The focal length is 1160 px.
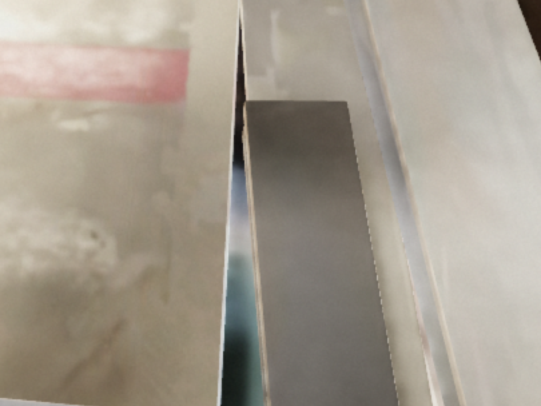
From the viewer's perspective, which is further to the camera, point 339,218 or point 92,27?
point 92,27

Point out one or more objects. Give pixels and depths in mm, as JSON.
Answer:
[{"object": "flat metal strip", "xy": [453, 46], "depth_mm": 350}]

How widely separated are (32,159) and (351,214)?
1176 mm

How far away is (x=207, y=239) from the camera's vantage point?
1.370 metres

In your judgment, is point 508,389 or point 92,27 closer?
point 508,389

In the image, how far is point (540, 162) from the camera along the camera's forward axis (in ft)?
1.054

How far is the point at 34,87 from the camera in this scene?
1.511 metres

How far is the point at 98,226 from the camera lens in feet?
4.490

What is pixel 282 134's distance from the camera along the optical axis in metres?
0.313

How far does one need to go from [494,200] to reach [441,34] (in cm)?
6.6

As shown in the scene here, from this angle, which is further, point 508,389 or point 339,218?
point 339,218

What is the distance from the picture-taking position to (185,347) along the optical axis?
1.270 meters

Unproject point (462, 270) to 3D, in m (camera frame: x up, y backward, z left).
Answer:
(-0.017, -0.295, -0.048)

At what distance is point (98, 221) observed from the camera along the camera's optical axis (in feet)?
4.507

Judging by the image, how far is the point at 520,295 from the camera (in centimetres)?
29.1

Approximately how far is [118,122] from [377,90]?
1.165m

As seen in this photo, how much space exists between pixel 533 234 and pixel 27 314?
3.405ft

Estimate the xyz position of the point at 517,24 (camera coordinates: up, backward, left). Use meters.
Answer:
(0.055, -0.359, -0.075)
